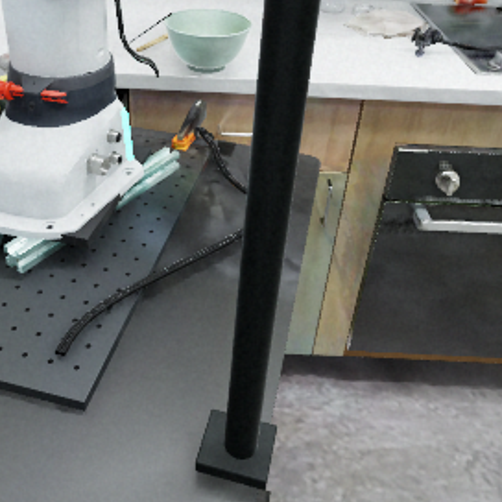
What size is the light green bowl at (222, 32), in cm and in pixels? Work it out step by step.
Physical size ≈ 13.7 cm
Edge pixels: (170, 41), (245, 41)
Size in the image = 245 - 170 = 75 px
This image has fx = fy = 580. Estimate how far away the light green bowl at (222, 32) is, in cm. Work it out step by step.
Depth = focal length · physical size / size in the image = 580 · 13.7 / 75 = 105.9 cm
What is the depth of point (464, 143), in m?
1.183
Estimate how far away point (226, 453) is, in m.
0.447
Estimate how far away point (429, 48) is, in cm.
127.6
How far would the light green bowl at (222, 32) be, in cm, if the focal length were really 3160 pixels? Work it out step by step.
Depth = focal length · physical size / size in the image = 3160 · 13.7 / 75 = 577.2 cm
